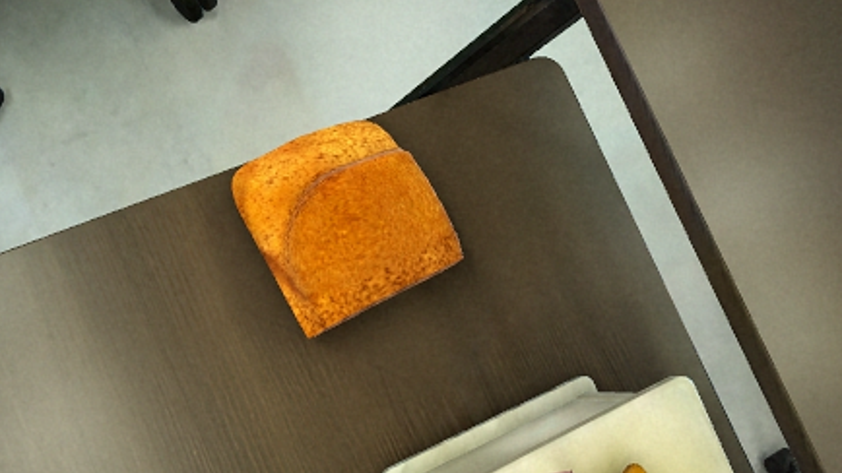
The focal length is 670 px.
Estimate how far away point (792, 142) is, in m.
0.33
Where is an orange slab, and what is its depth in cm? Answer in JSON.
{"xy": [317, 190], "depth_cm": 35.7}
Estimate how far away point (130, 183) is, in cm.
105.6
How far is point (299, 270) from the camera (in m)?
0.35
